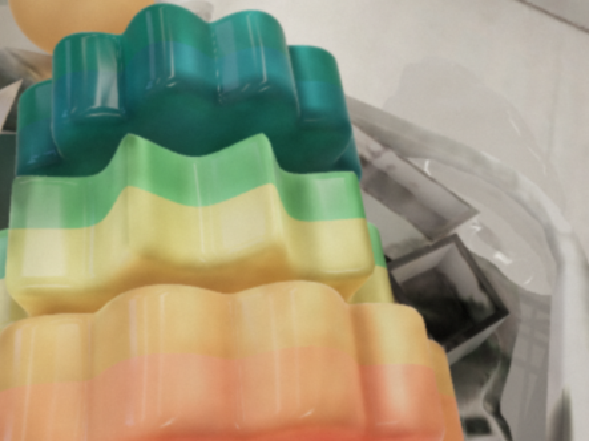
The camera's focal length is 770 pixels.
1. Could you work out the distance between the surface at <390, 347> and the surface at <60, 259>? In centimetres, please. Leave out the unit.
7.6
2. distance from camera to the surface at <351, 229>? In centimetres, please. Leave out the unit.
19.0
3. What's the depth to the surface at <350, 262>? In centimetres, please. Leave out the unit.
18.5
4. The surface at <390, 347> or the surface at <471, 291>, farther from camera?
surface at <471, 291>
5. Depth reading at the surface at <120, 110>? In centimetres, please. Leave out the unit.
19.4
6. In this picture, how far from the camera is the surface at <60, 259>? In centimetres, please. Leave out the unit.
17.5
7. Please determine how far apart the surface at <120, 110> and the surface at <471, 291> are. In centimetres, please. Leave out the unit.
16.0
